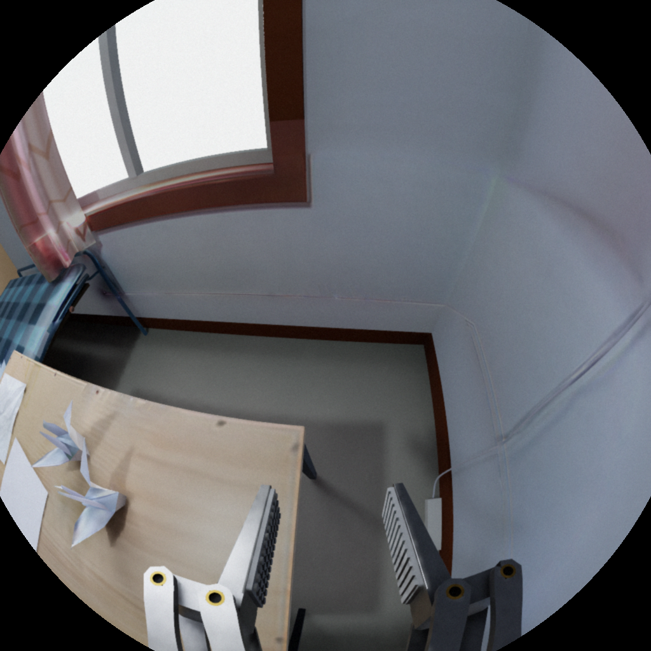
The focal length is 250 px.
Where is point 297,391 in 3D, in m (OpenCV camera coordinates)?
(-0.116, 0.278, 1.030)

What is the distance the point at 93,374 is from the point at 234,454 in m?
1.462

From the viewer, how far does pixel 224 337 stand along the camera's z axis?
119.8 centimetres

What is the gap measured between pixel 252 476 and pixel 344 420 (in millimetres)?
751

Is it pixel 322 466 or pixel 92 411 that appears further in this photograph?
pixel 322 466

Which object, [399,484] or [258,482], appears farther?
[258,482]

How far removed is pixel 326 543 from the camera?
0.654 m

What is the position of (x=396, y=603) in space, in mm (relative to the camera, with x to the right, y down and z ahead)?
(251, 984, 479)

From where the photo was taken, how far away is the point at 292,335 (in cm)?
118.2

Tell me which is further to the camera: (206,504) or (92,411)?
(92,411)

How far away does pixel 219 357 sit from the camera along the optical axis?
3.698ft

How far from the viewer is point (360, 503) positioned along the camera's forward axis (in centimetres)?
74.9

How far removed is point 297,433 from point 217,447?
0.338ft

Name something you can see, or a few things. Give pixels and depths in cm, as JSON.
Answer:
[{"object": "origami crane", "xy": [66, 445], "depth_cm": 19.7}]

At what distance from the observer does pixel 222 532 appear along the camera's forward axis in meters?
0.202

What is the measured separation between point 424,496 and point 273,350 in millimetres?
904

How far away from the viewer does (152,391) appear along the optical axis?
99.8 cm

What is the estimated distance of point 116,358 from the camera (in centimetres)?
109.9
